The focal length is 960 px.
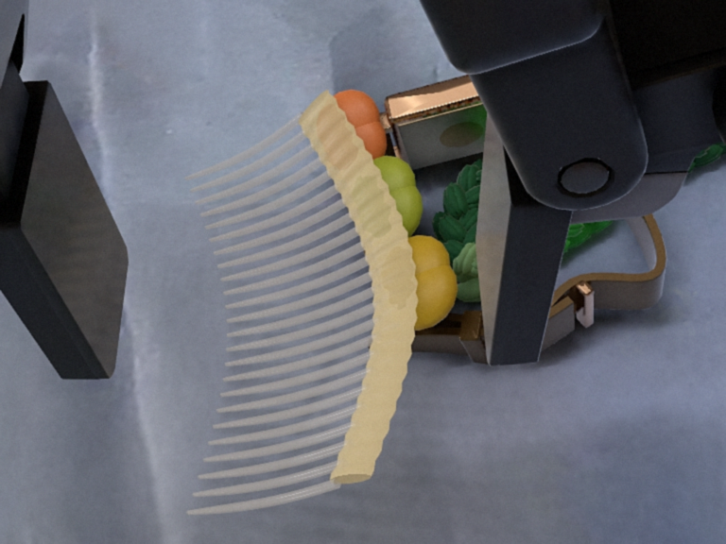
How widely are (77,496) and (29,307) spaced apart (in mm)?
73

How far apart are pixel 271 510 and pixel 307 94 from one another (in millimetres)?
102

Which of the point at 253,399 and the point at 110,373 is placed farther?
the point at 253,399

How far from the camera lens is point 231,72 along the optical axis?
24.0 centimetres

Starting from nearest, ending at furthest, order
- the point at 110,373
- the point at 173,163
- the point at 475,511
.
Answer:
the point at 110,373 < the point at 475,511 < the point at 173,163

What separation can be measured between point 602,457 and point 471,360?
0.03 meters

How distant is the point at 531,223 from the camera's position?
0.10 m

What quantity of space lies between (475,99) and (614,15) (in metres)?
0.10

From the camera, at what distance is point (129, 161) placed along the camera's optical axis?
8.93 inches

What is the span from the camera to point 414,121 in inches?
7.82

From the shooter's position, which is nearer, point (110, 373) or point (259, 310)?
point (110, 373)

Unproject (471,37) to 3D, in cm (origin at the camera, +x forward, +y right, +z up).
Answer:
(7.1, 0.8, 1.7)

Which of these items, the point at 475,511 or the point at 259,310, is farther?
the point at 259,310

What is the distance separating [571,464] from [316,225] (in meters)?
0.07

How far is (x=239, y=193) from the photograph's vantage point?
0.22 m

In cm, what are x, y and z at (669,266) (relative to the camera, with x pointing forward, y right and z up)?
(19.4, 6.2, 0.1)

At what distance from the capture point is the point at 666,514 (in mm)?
169

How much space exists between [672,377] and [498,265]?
0.268 ft

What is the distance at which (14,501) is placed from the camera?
0.579 feet

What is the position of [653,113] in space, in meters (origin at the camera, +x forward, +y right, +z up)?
(0.094, 0.028, 0.015)

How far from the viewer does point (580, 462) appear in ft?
0.58

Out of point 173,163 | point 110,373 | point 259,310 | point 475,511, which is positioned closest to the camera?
point 110,373

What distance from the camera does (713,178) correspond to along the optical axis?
0.20 meters
